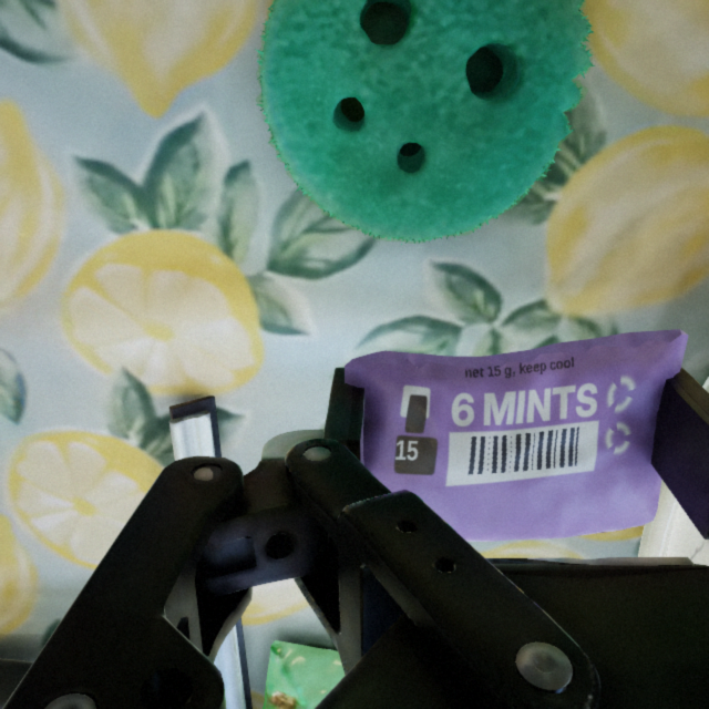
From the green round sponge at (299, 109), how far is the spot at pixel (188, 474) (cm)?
My estimate is 13.2 centimetres.

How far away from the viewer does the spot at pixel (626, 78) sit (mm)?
It's about 240 millimetres away.

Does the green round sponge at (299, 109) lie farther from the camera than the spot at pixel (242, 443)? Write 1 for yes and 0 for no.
0

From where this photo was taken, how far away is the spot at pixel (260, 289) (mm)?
I'd estimate 272 millimetres.

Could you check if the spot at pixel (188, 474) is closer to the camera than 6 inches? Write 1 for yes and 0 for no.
1

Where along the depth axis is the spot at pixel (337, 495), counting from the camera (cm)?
10.9 centimetres from the camera.

